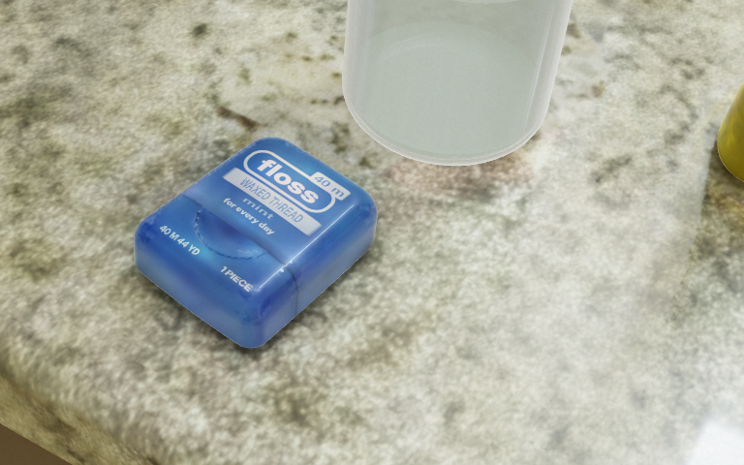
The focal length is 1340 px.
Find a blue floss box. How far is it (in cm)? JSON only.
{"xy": [242, 245], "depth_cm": 31.4}
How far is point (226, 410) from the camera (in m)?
0.305
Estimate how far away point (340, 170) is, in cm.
35.9
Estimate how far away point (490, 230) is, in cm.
34.8
